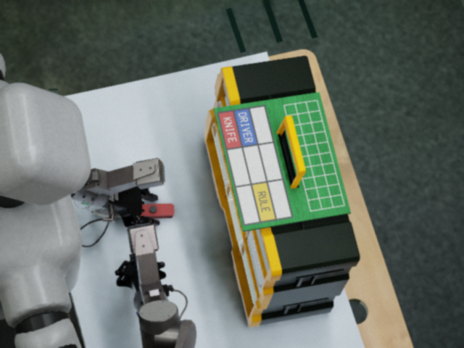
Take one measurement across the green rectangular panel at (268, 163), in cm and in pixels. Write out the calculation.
Physical size ≈ 19.0 cm
Opposite edges: (229, 173), (334, 148)
Apparent size = √((334 - 229)² + (173 - 148)²) = 108 px
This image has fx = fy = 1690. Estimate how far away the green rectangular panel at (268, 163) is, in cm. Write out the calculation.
Depth = focal length × physical size / apparent size = 1690 × 19.0 / 108 = 297.3 cm
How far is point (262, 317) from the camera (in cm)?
305.6
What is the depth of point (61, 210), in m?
2.508
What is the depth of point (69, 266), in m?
2.532
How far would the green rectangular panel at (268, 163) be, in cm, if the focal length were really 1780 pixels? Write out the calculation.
Depth = focal length × physical size / apparent size = 1780 × 19.0 / 108 = 313.1 cm
